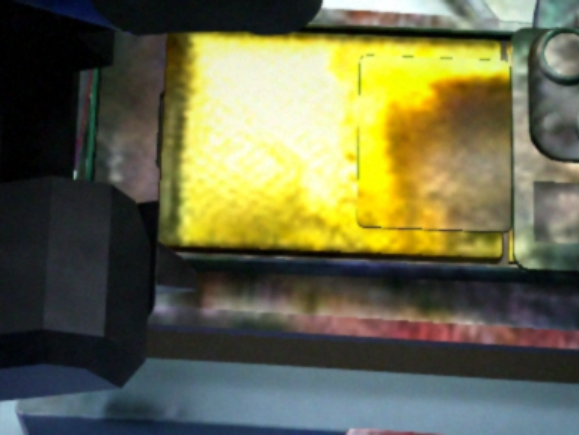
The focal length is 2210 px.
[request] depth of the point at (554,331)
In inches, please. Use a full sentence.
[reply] The camera is separated from the point at (554,331) by 22.3 in.
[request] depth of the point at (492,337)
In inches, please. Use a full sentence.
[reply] The camera is separated from the point at (492,337) by 22.3 in.
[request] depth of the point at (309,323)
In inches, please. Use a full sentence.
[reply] The camera is separated from the point at (309,323) by 22.3 in.
